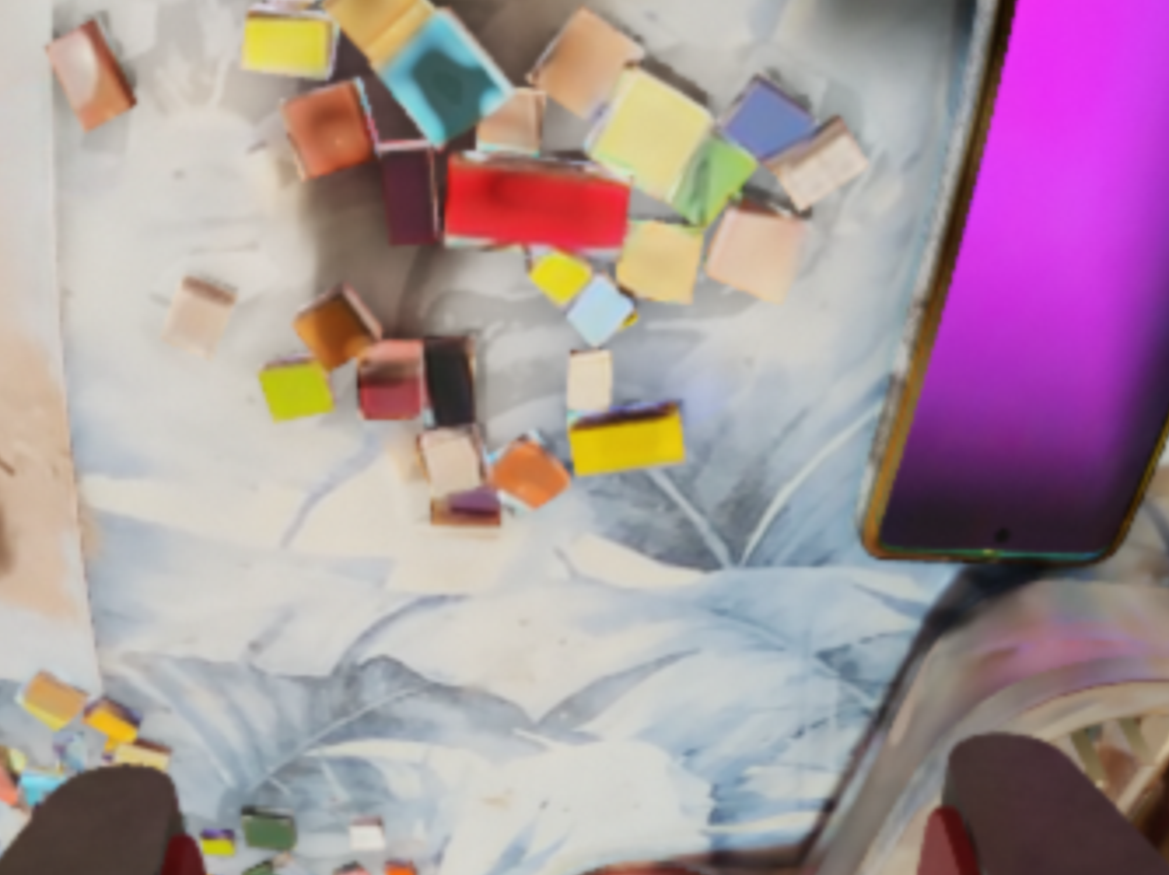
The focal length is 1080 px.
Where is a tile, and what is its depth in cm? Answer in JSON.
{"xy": [596, 432], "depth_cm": 25.5}
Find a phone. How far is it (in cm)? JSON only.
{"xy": [1090, 36], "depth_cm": 19.3}
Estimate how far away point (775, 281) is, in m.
0.232
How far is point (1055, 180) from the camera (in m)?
0.213
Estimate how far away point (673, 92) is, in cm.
20.7
